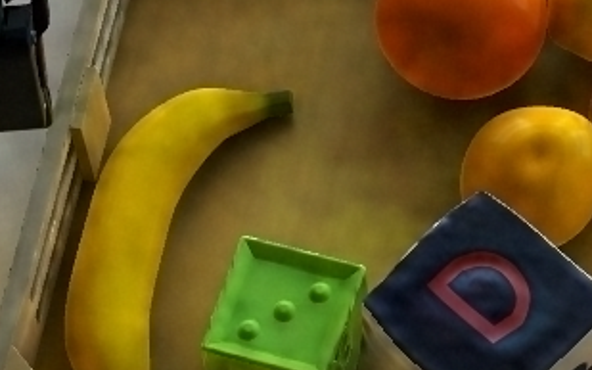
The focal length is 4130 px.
Q: What's the straight distance from pixel (152, 75) over to the banana located at (131, 219) (metres)? Round it.
A: From pixel (152, 75) to the banana located at (131, 219) it is 0.1 metres.
Q: Depth reading at pixel (230, 52) (metres)? Round it.
A: Pixel (230, 52) appears at a camera distance of 1.8 metres.
Q: is the orange fruit located at (485, 10) closer than 4 metres to the camera
A: Yes.
Q: At what distance from the camera does the banana located at (131, 219) appear (metres)? Round it.
A: From the viewpoint of this photo, the banana located at (131, 219) is 1.7 metres away.
